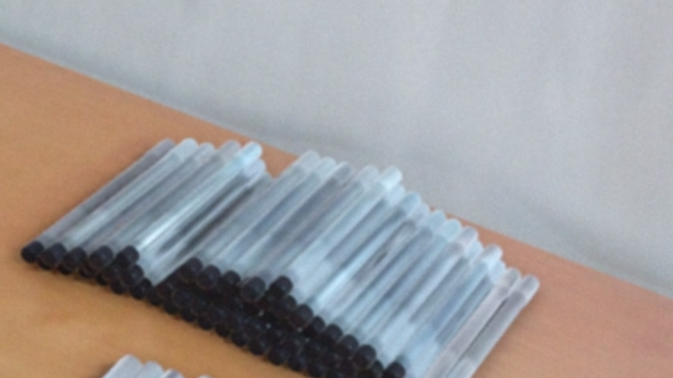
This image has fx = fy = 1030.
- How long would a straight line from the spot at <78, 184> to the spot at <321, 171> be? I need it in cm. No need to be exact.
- 13 centimetres
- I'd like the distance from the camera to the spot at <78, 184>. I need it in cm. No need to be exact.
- 57 centimetres
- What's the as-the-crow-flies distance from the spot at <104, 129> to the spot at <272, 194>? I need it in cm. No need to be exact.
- 14 centimetres
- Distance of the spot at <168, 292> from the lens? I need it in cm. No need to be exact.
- 48 centimetres
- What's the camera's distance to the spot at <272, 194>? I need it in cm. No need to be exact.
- 54 centimetres
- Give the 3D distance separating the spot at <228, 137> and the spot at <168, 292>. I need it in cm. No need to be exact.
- 19 centimetres
